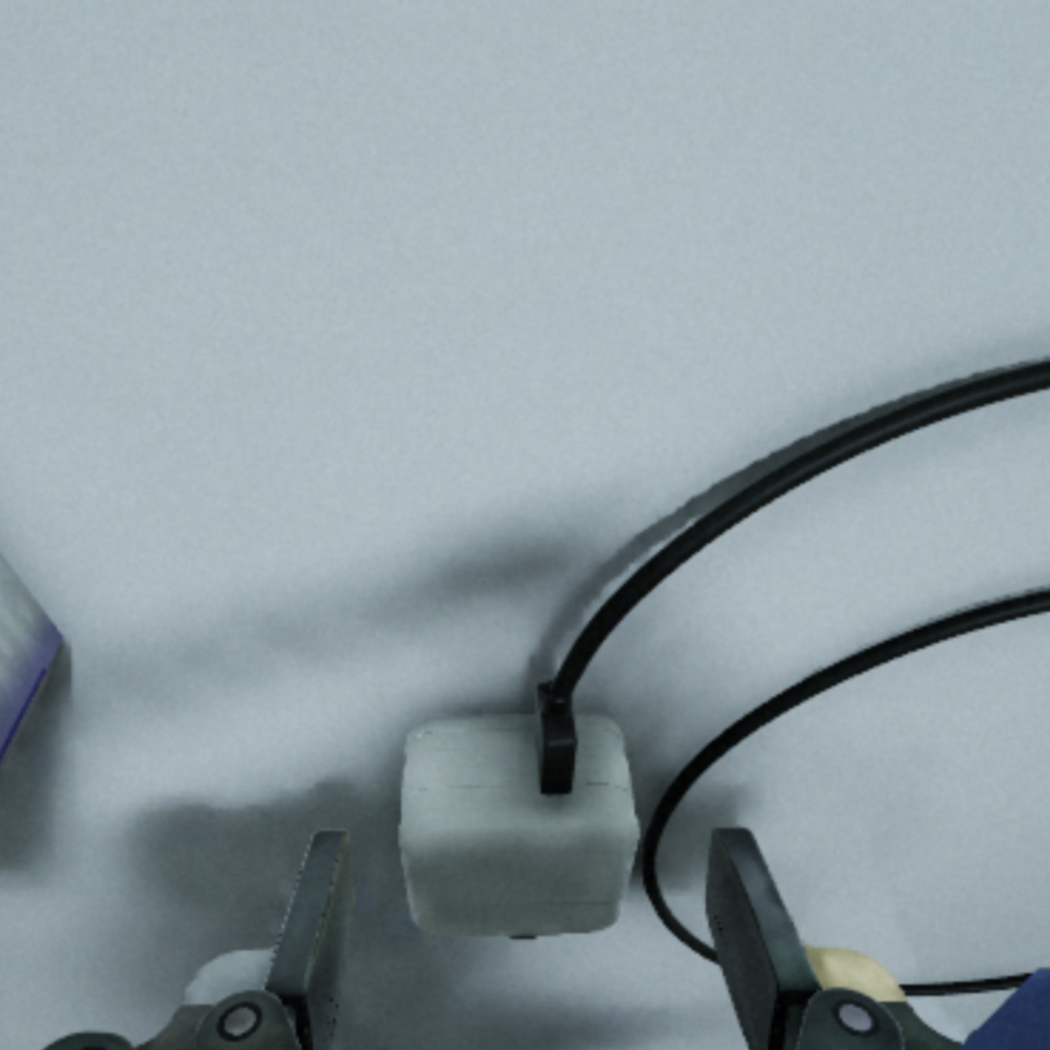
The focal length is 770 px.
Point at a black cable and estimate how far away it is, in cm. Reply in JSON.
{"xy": [1011, 388], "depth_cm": 10.3}
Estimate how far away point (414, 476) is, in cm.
11.8
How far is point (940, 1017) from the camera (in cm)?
28.1
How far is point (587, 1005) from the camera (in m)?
0.27
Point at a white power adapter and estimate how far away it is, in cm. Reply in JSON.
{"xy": [533, 843], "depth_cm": 13.8}
